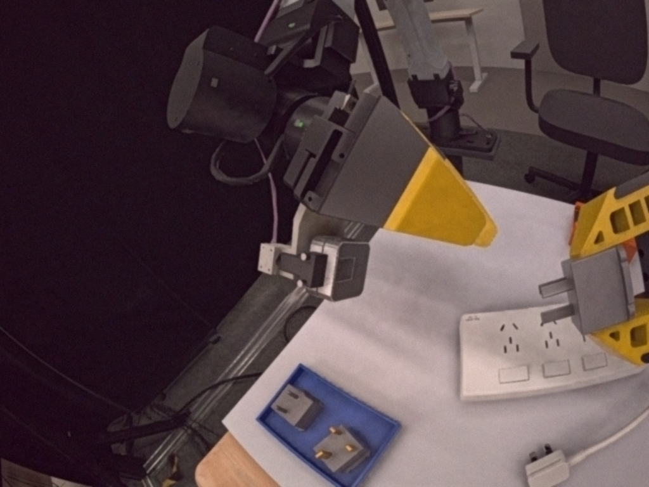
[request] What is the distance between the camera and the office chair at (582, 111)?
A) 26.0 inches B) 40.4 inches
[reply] A) 26.0 inches
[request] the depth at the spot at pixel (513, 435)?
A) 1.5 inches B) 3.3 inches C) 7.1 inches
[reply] C) 7.1 inches
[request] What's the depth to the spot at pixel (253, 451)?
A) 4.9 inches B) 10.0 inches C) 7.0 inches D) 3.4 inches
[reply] B) 10.0 inches
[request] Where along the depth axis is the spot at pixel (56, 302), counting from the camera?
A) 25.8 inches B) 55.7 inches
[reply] A) 25.8 inches
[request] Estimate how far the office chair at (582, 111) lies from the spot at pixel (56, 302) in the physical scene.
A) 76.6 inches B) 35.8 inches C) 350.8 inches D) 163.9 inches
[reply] A) 76.6 inches
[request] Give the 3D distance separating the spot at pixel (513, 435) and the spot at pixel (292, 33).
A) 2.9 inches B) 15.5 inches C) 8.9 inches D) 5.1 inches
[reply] B) 15.5 inches
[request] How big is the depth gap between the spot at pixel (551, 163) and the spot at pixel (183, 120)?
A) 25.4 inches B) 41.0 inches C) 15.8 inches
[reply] B) 41.0 inches
